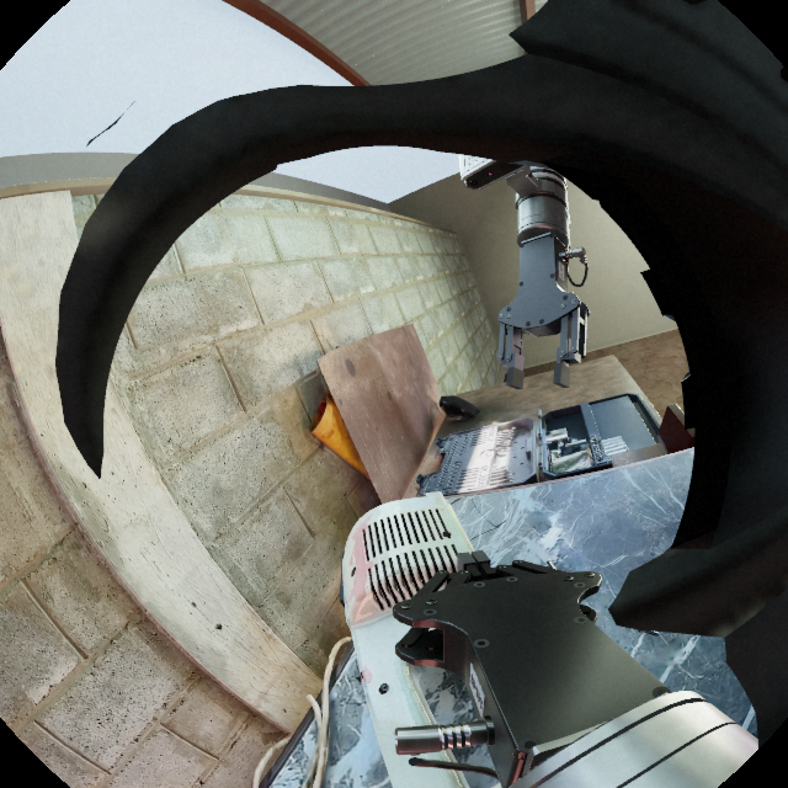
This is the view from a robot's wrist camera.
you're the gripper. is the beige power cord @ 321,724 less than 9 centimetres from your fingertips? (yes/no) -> No
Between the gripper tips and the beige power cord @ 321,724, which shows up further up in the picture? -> The gripper tips
